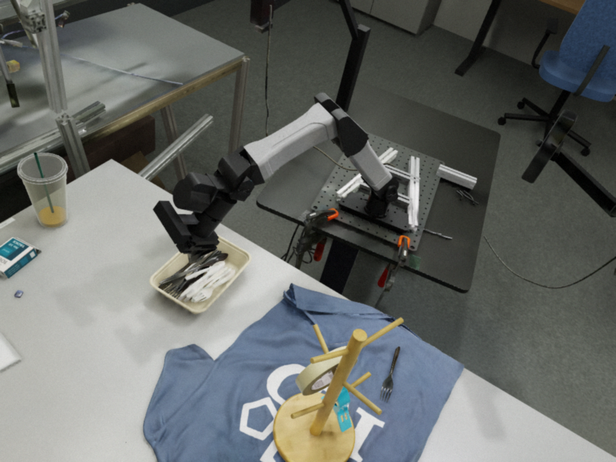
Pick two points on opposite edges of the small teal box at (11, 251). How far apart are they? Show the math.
Physical size ≈ 7.3 cm
Endpoints: (4, 242), (23, 266)
Size in pixels = √((23 − 4)² + (266 − 242)²) = 31 px
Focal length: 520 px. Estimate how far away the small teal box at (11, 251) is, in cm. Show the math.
Depth = focal length × physical size ÷ size in pixels = 520 × 7.3 ÷ 31 = 122.5 cm
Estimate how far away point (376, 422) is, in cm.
106.5
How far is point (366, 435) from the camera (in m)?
1.04
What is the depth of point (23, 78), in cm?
168.0
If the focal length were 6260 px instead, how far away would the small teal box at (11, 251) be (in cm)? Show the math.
Depth = focal length × physical size ÷ size in pixels = 6260 × 7.3 ÷ 31 = 1474.1 cm
